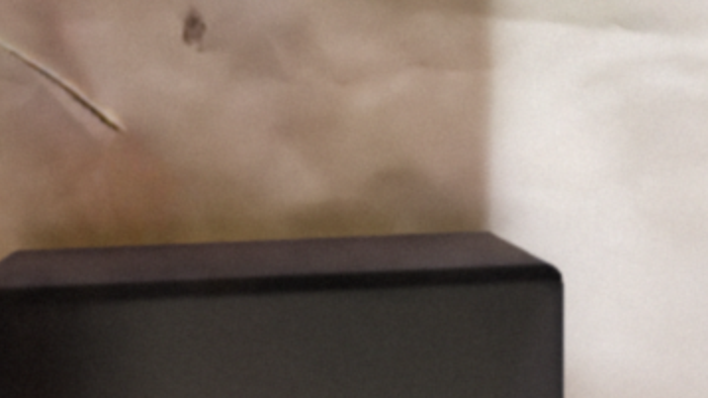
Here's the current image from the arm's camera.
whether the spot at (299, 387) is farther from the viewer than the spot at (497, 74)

no

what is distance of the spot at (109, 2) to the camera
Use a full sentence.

From where the picture was taken, the spot at (109, 2) is about 0.207 meters away.

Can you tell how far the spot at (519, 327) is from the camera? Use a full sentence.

In camera coordinates, the spot at (519, 327) has a depth of 0.171 meters.

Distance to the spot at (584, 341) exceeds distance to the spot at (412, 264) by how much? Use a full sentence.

Along the optical axis, the spot at (584, 341) is offset behind the spot at (412, 264) by 0.053 meters.

